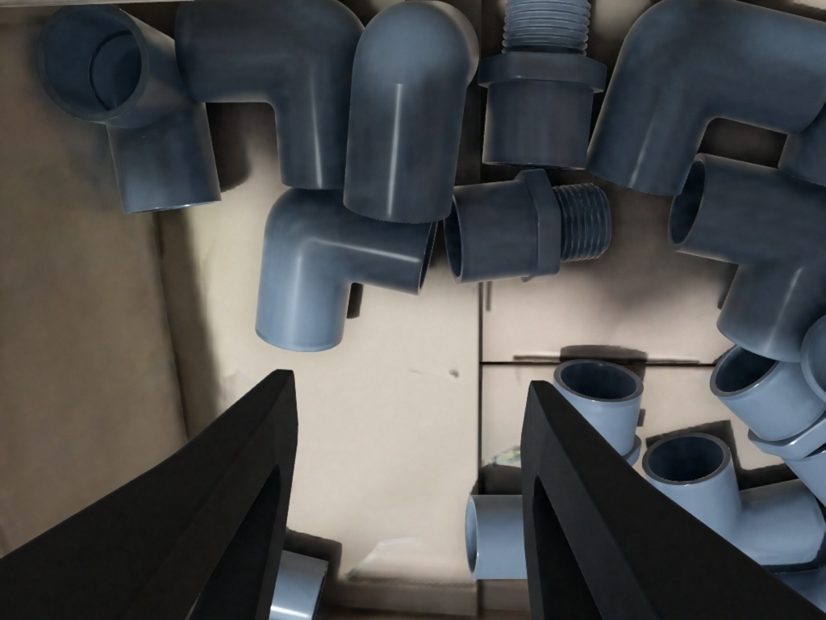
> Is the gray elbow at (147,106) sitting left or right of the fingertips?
left
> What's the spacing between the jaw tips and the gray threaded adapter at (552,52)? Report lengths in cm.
10.0
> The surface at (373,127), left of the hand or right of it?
left
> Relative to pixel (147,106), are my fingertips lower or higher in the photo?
lower
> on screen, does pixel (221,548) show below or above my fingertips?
below
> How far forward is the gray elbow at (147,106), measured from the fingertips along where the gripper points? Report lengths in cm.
7.7
